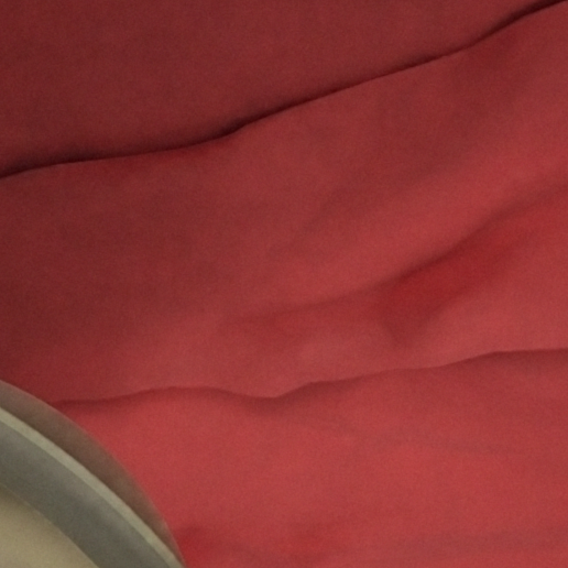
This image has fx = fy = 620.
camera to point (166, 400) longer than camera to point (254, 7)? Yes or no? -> yes
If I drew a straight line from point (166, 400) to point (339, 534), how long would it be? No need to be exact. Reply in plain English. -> Best guess: 4 inches.
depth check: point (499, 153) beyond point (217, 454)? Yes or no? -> no
